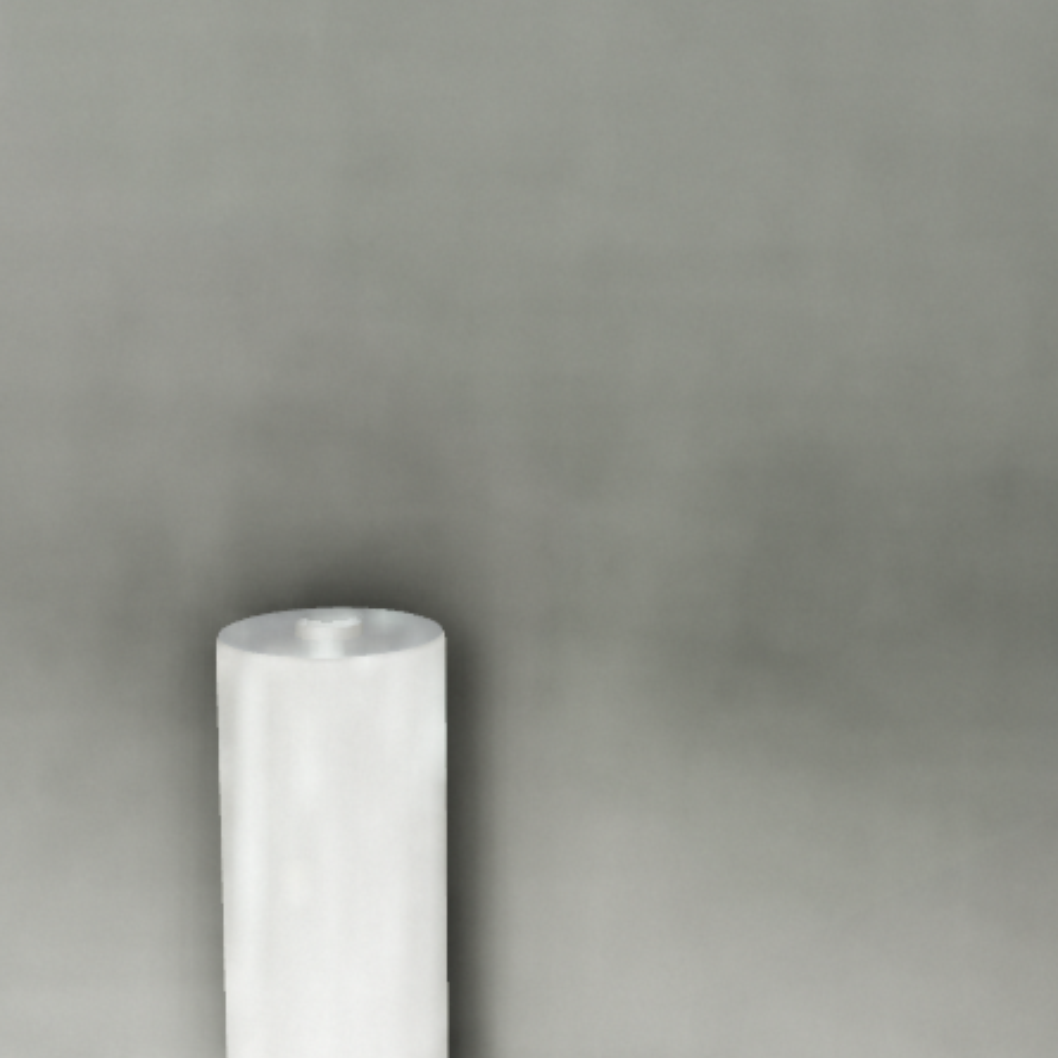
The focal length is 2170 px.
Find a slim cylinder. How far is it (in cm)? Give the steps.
Location: (291, 904)
Opposite edges: (224, 926), (446, 922)
Size in pixels = √((446 − 224)² + (926 − 922)²) = 222 px
Real size ≈ 1.4 cm
Distance from the camera = focal length × real size / size in pixels = 2170 × 1.4 / 222 = 13.7 cm
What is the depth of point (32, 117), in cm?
14.0
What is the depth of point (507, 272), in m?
0.142
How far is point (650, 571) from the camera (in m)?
0.145
